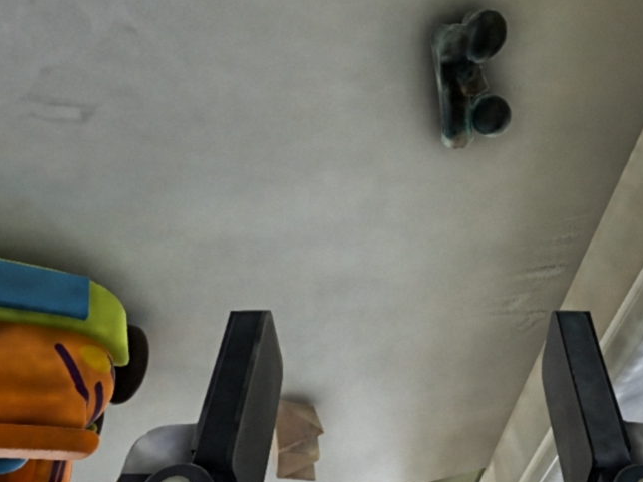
Query: Tell me the sideways distance I'd have to cover to line up with the surface at <435, 267>.
Result: Right by 0.3 in.
